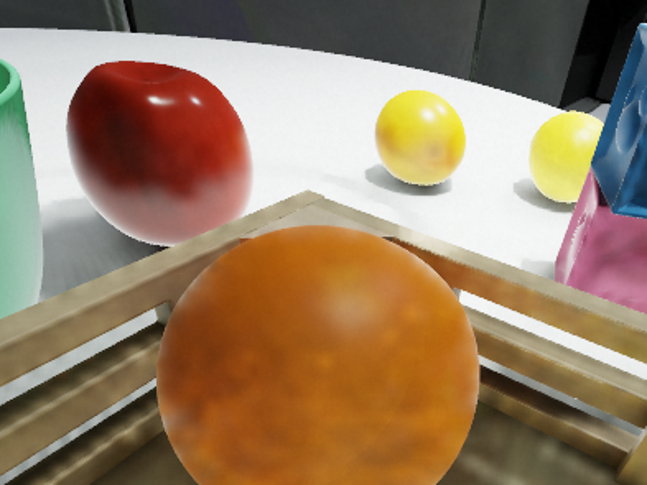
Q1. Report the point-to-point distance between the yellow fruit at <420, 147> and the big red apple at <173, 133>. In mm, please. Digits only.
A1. 142

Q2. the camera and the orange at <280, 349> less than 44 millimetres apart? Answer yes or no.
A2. No

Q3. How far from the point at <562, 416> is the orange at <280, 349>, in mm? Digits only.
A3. 98

